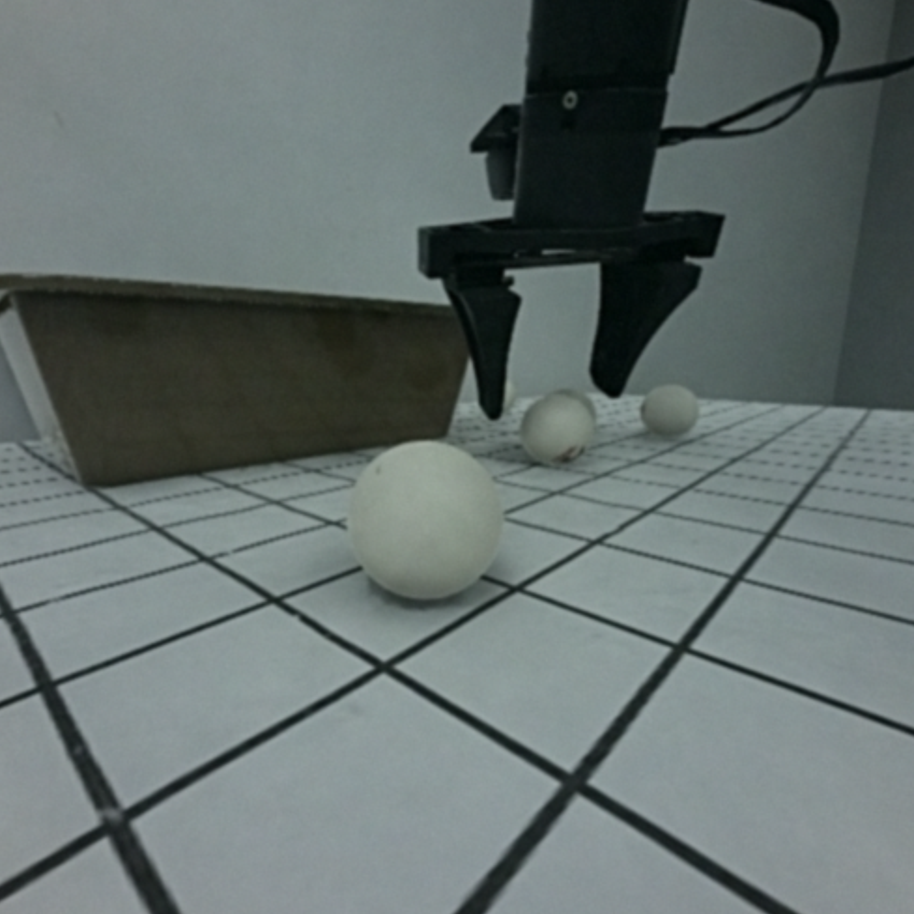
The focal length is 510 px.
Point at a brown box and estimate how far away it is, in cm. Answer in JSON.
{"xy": [402, 365], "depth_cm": 32.6}
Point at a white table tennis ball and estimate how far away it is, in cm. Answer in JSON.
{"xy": [675, 417], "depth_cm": 36.2}
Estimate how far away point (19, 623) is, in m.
0.116
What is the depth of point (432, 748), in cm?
7.9
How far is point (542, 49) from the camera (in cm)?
19.1
